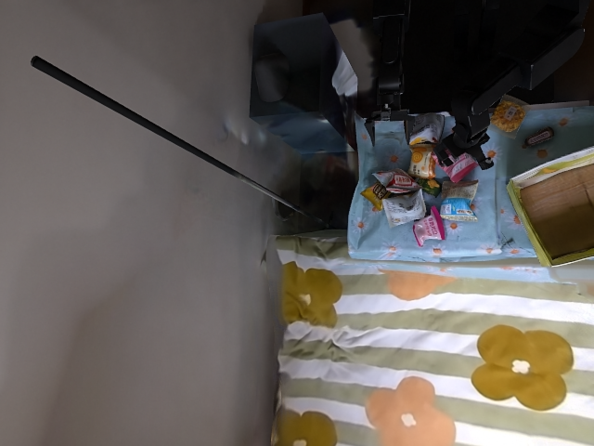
Estimate depth: the spot at pixel <386, 204>.
[1] 5.54 m [2] 11.75 m [3] 1.23 m [4] 2.61 m
Answer:
3
In this image, is the pale snack bag at <414, 205> over 0.5 m away from the camera?
[1] Yes [2] No
Answer:
1
How far off is the spot at pixel <517, 346> from the waffle at <512, 116>?
[1] 0.73 m [2] 0.14 m [3] 0.42 m [4] 0.24 m
Answer:
1
distance from the spot at pixel <386, 90> to the pale snack bag at <414, 205>?
[1] 0.57 m [2] 0.34 m [3] 0.94 m
Answer:
2
